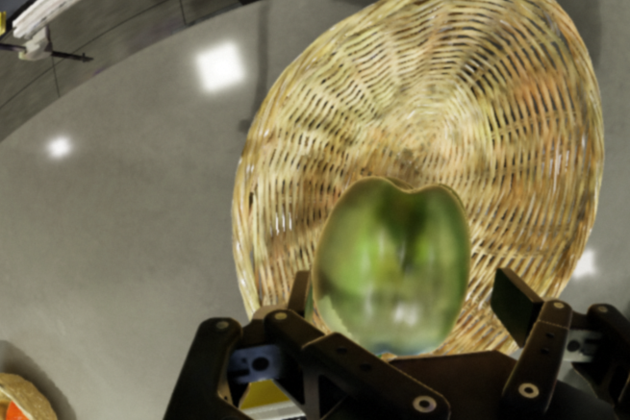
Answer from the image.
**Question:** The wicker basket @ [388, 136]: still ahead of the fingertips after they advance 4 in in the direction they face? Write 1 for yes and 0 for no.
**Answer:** 0

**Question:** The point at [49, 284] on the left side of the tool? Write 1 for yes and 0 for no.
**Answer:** 1

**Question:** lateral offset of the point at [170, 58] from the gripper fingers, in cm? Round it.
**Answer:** 13 cm to the left

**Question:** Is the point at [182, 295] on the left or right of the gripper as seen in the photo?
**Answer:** Left

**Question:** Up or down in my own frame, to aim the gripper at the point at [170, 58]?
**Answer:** Up

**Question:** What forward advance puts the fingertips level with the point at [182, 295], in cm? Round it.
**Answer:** Approx. 5 cm

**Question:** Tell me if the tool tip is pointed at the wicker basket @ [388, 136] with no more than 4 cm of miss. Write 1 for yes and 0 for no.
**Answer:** 0

